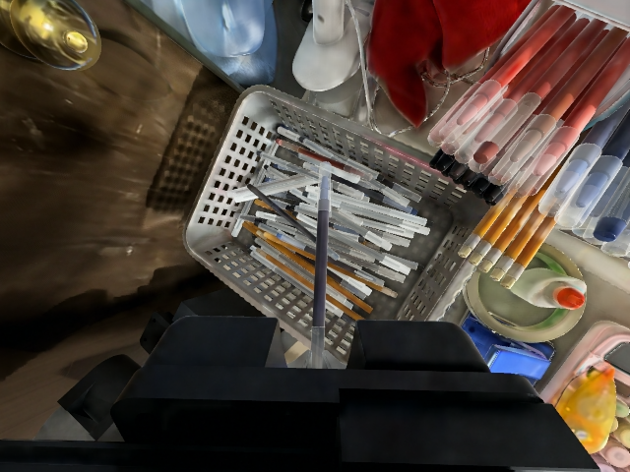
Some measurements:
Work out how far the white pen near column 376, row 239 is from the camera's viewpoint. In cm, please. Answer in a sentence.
The estimated depth of the white pen near column 376, row 239 from the camera is 30.5 centimeters.
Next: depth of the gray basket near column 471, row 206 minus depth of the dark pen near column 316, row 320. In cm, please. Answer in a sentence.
The depth gap between the dark pen near column 316, row 320 and the farther gray basket near column 471, row 206 is 10.1 centimeters.
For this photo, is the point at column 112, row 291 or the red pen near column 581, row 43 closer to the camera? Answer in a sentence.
In the depth comparison of the point at column 112, row 291 and the red pen near column 581, row 43, the closer one is the red pen near column 581, row 43.
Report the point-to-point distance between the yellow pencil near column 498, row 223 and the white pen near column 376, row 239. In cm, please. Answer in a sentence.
The estimated distance from the white pen near column 376, row 239 to the yellow pencil near column 498, row 223 is 12.9 centimeters.
